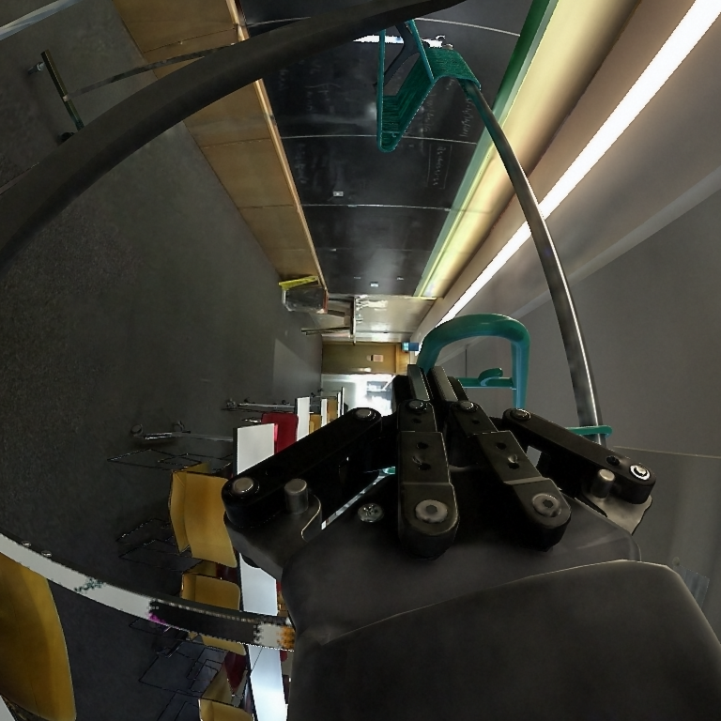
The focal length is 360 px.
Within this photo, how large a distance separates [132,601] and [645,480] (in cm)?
37.1

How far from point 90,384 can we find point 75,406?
0.501 feet

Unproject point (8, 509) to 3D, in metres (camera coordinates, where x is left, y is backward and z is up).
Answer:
(1.359, -0.833, -0.575)

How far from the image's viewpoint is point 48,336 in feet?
3.74

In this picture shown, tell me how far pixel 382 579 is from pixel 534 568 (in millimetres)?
31

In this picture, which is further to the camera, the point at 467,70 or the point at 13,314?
the point at 13,314

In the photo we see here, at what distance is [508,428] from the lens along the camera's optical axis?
0.11 m

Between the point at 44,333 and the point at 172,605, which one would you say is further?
the point at 44,333

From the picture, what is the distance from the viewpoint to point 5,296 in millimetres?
875

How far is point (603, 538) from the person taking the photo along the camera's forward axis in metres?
0.06

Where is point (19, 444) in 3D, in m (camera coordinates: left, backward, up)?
(1.352, -0.948, -0.333)

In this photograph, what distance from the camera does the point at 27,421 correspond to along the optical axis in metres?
1.01

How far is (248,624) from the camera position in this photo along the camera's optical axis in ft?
0.75

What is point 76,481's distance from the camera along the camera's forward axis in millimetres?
1280

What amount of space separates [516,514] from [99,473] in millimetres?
2041

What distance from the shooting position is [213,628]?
8.85 inches

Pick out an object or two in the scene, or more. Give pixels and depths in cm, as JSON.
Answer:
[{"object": "green hanger", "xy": [513, 327], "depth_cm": 12.5}]

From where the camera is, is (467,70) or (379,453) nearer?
(379,453)
